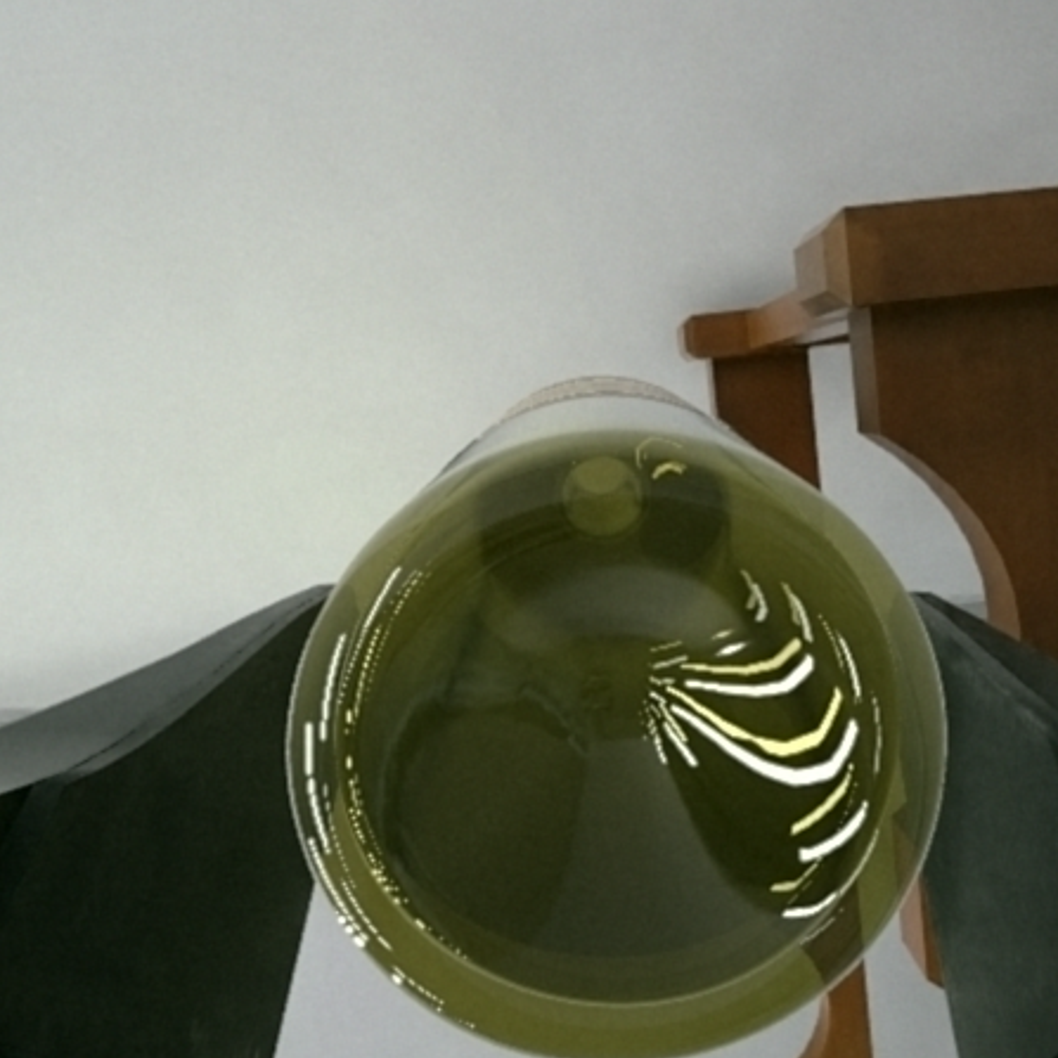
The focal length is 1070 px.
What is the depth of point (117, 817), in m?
0.083
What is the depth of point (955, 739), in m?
0.120
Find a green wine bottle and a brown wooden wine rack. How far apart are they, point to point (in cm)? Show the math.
Green wine bottle: pixel (555, 810), depth ≈ 12.7 cm
Brown wooden wine rack: pixel (919, 280), depth ≈ 16.9 cm
Difference in the image plane ≈ 9.0 cm
Depth difference = 16.9 - 12.7 = 4.2 cm
Distance = √(difference in the image plane² + depth difference²) = √(9.0² + 4.2²) = 9.9 cm
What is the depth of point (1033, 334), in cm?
17.7
